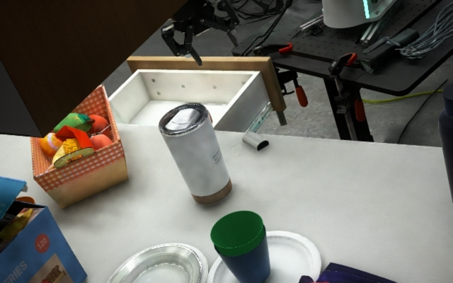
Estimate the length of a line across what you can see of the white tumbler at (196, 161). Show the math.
Actual span ≈ 8.0 cm
Endpoints: (178, 168), (222, 153)
Apparent span = √((222 - 178)² + (168 - 153)²) = 46 px
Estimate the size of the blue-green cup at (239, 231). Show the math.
Actual span ≈ 8.1 cm
Endpoints: (214, 244), (262, 220)
Apparent span = √((262 - 214)² + (244 - 220)²) = 54 px
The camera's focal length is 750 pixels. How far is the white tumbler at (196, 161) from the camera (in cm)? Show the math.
Distance = focal length × actual span / apparent span = 750 × 8.0 / 46 = 130.4 cm
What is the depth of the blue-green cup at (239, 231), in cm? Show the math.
Distance = focal length × actual span / apparent span = 750 × 8.1 / 54 = 112.5 cm
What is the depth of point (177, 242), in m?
1.267
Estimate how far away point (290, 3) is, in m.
2.208
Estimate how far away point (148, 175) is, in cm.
146.2
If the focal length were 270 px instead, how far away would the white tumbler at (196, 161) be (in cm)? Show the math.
Distance = focal length × actual span / apparent span = 270 × 8.0 / 46 = 47.0 cm
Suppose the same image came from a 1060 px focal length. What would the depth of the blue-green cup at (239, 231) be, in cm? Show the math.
Distance = focal length × actual span / apparent span = 1060 × 8.1 / 54 = 159.0 cm
